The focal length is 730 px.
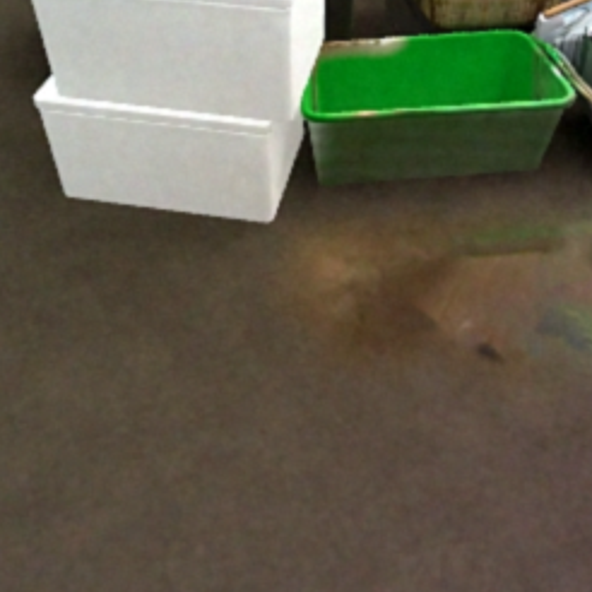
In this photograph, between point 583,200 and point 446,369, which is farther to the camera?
point 583,200

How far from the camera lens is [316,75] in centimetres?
202.2

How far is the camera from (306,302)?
1.658 m

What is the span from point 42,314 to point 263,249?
522 mm

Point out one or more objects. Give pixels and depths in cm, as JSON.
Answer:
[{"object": "green plastic crate", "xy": [504, 111], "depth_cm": 177.7}]

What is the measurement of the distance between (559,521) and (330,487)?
408 millimetres

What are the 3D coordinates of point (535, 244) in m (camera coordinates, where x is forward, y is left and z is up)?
(1.774, -0.593, 0.129)

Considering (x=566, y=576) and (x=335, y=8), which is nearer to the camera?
(x=566, y=576)

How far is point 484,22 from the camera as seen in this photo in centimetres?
214.0

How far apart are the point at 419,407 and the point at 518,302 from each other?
382 mm

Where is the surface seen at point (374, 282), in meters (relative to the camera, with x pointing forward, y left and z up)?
(1.695, -0.183, 0.033)

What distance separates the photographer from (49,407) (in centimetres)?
148.1

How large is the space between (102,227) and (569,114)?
4.615 feet

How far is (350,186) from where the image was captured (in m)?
1.936

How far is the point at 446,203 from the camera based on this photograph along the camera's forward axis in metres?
1.884

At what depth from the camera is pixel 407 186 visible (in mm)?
1933

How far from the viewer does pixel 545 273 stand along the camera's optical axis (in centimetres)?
170.6

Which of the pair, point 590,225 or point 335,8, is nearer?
point 590,225
